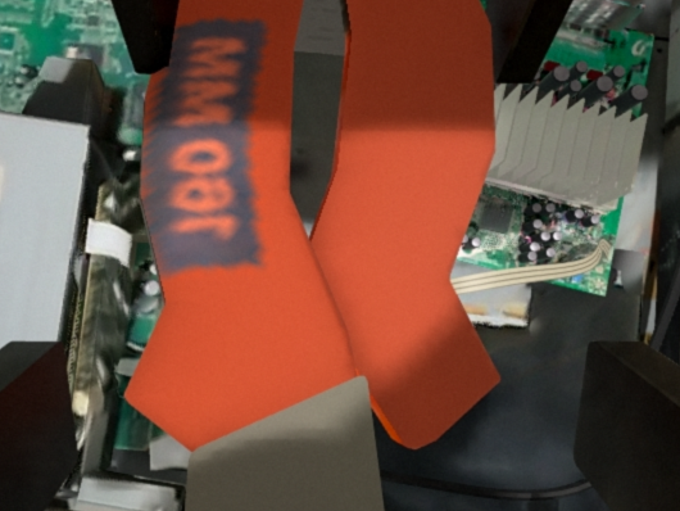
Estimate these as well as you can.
If I drew a straight line from the point at (579, 252) to the orange handled pliers located at (288, 507), how long would it be (metres)? Number only. 0.229
What distance is the orange handled pliers located at (288, 507) from the camera at (metres)? Number only. 0.080
How far away from the viewer does the point at (293, 132) sit (metres)? Number only. 0.267
Find the real distance, not the image one, between the point at (158, 12) and the point at (580, 22). (Unit: metres) Number only. 0.249
